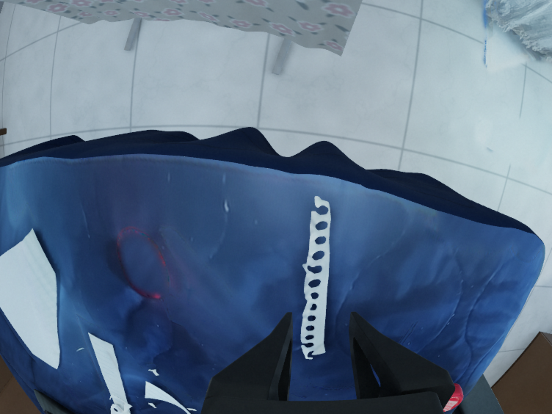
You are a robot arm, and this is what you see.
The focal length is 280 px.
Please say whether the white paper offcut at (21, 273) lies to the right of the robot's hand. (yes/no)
No.
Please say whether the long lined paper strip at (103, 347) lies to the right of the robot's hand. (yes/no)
No.
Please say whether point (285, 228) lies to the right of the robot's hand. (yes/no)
No.
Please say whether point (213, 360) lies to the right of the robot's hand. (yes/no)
No.
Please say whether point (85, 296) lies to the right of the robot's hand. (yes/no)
No.
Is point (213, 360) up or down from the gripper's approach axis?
Down.
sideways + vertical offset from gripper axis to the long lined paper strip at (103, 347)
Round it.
Left: 20 cm, down: 7 cm.
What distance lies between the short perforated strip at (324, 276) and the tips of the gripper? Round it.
3 cm.
